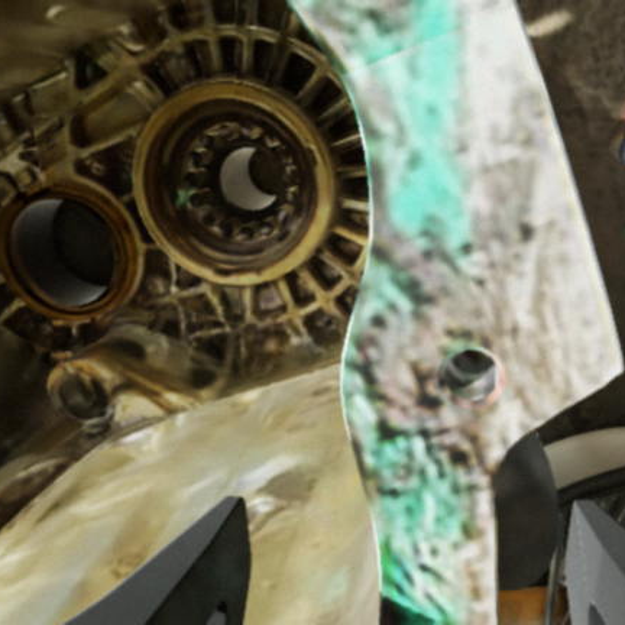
In the direction the gripper is pointing, how far off is the surface at (70, 533)? About 15.2 cm, forward only.
Please state the horizontal and vertical adjustment that aligns the gripper's axis with the surface at (70, 533). Shift 14.3 cm to the left and 14.3 cm down.
State the distance between the gripper fingertips and the surface at (154, 5). The gap is 36.0 cm.
